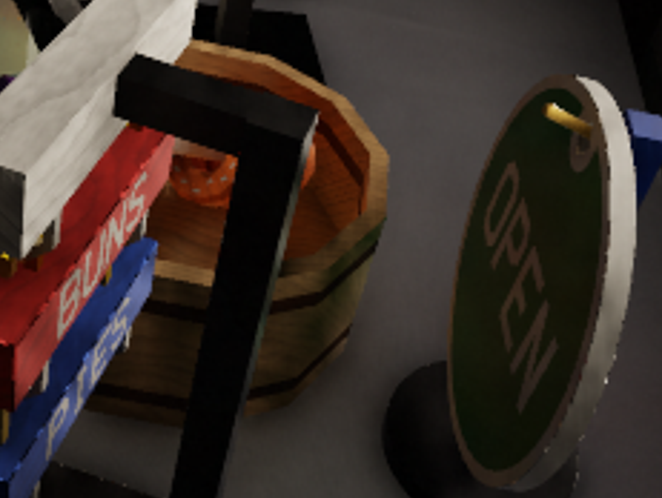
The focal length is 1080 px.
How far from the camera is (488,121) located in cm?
59.9

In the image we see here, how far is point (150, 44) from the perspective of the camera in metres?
0.223

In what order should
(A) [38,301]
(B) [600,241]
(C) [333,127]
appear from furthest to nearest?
(C) [333,127] > (B) [600,241] > (A) [38,301]

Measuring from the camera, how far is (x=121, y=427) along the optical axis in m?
0.398

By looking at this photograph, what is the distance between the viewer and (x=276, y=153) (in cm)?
20.8

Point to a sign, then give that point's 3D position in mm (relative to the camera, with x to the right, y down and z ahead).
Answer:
(543,321), at (65, 22, 331)

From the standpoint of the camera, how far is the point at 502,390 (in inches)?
13.96

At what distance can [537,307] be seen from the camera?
0.338 m

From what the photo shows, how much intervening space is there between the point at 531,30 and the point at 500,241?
1.133 ft

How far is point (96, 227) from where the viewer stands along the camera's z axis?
234 millimetres

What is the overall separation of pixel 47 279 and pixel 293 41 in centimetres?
39.5

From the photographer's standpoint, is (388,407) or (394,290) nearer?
(388,407)

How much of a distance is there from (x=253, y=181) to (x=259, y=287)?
0.028 metres

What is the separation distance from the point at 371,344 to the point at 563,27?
13.39 inches

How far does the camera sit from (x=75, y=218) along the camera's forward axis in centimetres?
23.5

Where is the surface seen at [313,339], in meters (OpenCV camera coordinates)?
(-0.006, 0.033, 0.402)

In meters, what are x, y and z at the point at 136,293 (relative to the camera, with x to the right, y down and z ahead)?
(-0.052, 0.012, 0.292)

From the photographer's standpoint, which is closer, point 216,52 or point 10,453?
point 10,453
